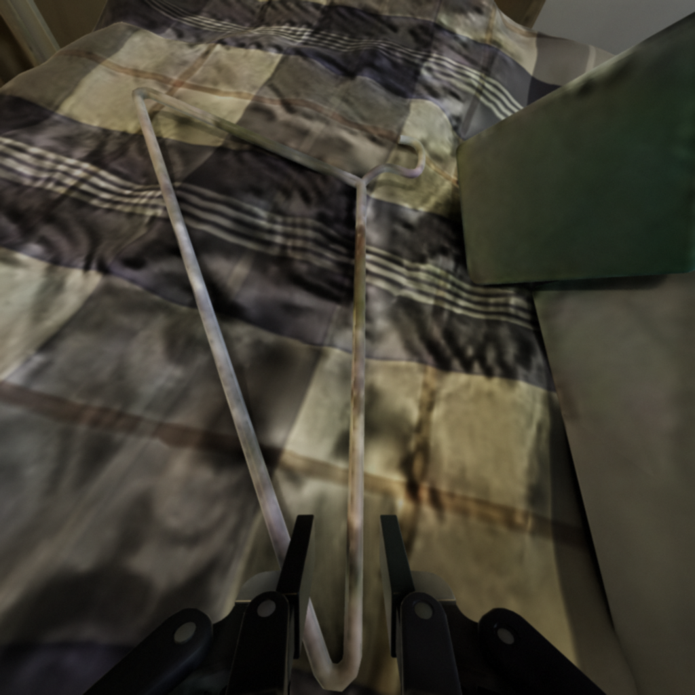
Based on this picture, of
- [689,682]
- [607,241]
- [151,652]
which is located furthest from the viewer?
[607,241]

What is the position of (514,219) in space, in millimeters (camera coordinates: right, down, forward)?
(118, -90, 196)

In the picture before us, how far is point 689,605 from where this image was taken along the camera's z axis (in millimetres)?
121

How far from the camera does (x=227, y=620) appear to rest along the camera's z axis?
0.250 ft

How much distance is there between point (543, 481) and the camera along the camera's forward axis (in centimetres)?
15.6

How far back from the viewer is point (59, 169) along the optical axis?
0.719ft

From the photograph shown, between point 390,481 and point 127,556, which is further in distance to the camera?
point 390,481

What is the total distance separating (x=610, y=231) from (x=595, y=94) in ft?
0.227

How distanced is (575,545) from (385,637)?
10.9 centimetres

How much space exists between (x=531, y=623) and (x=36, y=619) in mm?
202

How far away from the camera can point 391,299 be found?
0.716ft

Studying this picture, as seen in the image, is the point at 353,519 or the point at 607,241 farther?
the point at 607,241

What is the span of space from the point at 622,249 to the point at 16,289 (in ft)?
1.190

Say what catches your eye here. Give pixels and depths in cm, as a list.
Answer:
- hanger (328,671): 11.7 cm

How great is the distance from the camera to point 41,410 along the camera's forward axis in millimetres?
143

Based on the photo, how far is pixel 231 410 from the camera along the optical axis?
152 mm

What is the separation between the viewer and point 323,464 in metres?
0.159

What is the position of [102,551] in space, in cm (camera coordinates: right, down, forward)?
(-10.2, 8.5, 11.7)
